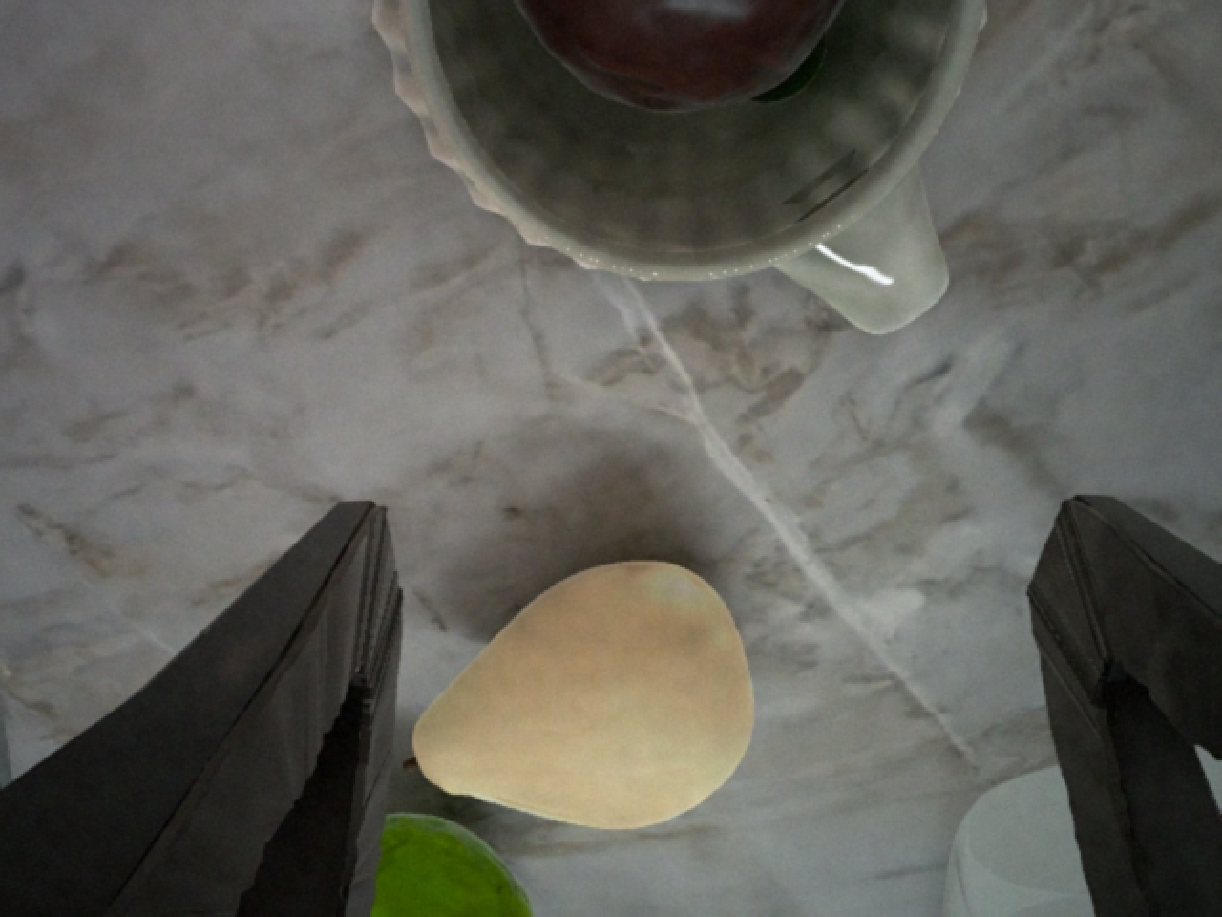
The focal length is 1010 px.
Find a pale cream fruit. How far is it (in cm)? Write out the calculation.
Position in the image: (566, 700)
Edge pixels: (510, 807), (720, 598)
Size in pixels = sqrt((720 - 510)^2 + (807 - 598)^2) = 296 px
Actual size ≈ 7.5 cm
Depth = focal length * actual size / size in pixels = 1010 * 7.5 / 296 = 25.6 cm
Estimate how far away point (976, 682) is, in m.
0.306
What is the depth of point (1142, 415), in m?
0.259
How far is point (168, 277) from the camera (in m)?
0.240
